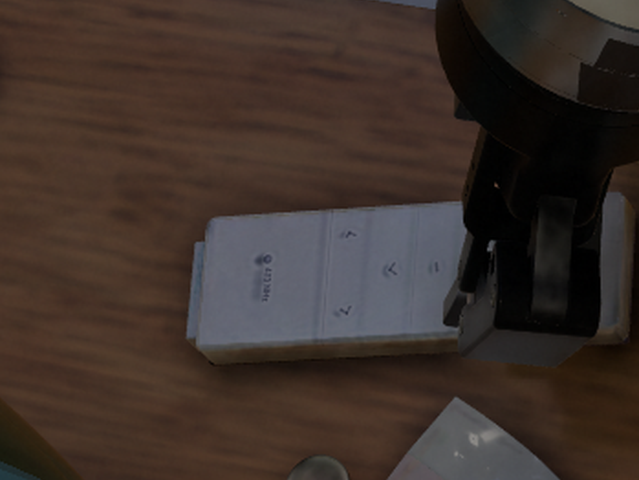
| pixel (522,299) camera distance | 3.6 feet |
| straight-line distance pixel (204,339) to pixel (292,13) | 0.4 feet |
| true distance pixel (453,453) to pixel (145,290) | 0.4 feet |
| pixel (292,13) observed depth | 4.4 feet |
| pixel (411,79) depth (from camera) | 4.3 feet |
